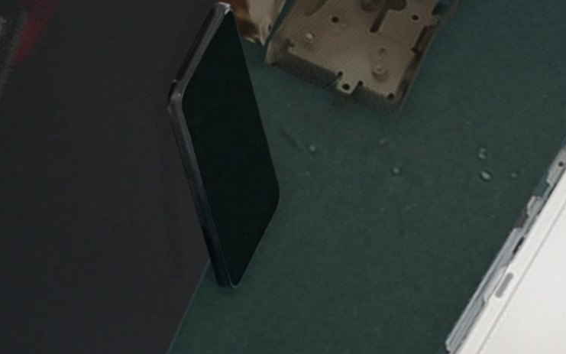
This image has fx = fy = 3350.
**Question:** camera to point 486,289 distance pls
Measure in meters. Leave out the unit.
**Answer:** 1.78

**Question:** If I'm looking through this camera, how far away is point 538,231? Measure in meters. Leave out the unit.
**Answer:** 1.80

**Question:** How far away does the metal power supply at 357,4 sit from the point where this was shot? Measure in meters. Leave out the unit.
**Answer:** 1.92

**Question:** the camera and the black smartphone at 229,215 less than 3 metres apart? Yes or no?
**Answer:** Yes

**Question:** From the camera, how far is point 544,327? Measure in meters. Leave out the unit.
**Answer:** 1.77

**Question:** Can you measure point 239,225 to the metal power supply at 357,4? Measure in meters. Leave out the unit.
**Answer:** 0.18

